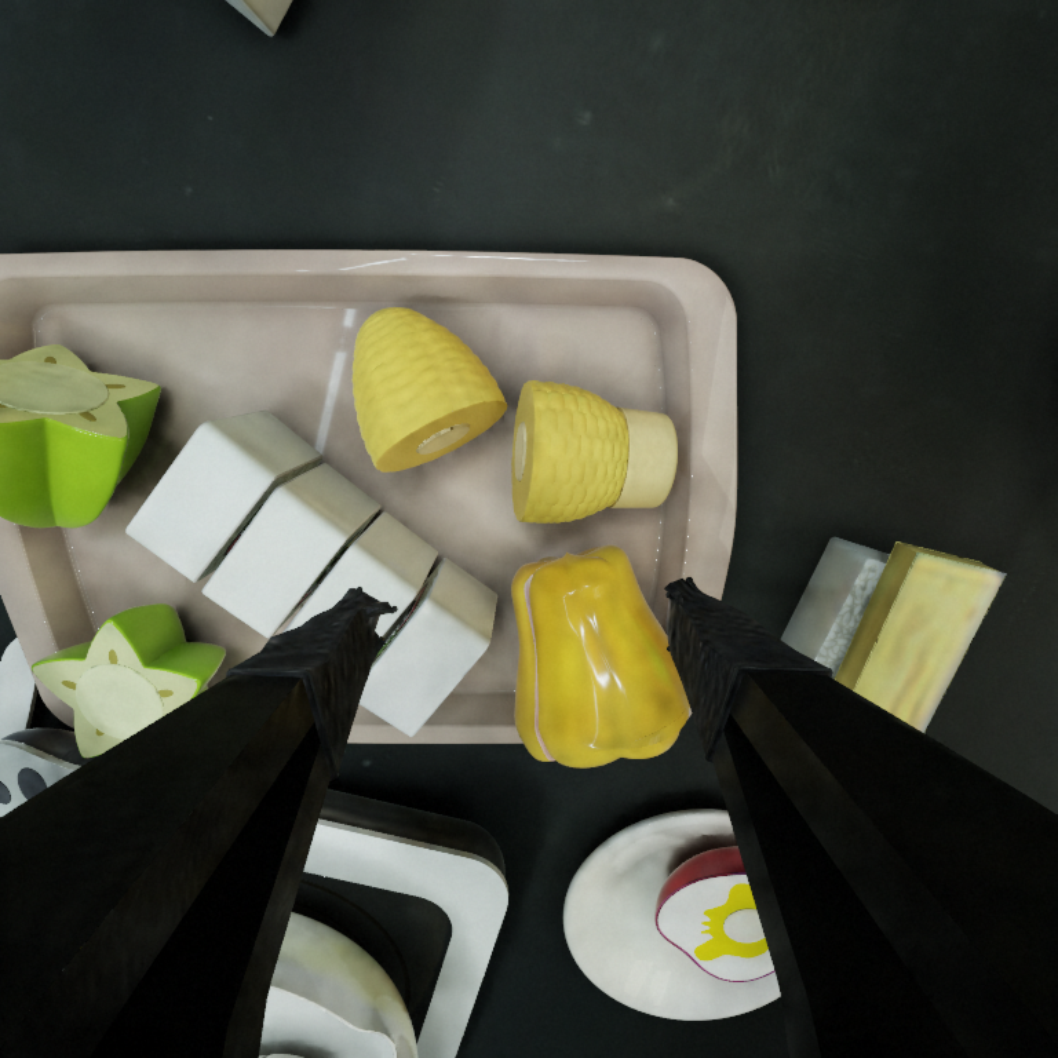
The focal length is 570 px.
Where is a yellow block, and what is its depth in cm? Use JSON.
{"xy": [909, 652], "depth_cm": 16.0}
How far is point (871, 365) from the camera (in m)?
0.168
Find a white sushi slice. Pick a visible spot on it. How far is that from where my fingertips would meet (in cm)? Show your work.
Where the fingertips would meet: at (529, 598), depth ~ 11.1 cm
White sushi slice: at (312, 503), depth ~ 14.6 cm
Ahead = object depth - fingertip depth = 14.6 - 11.1 = 3.5 cm
Right of the fingertips ~ -5.5 cm
Down from the fingertips ~ -2.0 cm
Straight-line distance = sqrt(ahead**2 + right**2 + down**2) = sqrt(3.5**2 + (-5.5)**2 + (-2.0)**2) = 6.8 cm
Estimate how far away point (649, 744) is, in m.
0.144
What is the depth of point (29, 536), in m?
0.175
